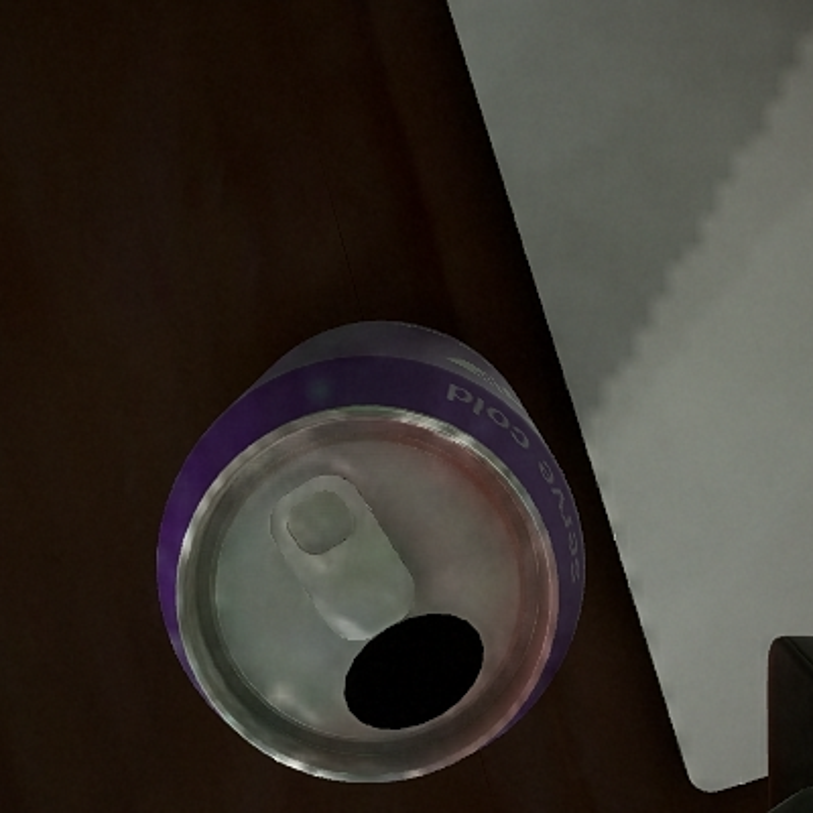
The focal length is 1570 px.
Width across the purple soda can, please. Answer in centimetres. Round it.
about 6 cm
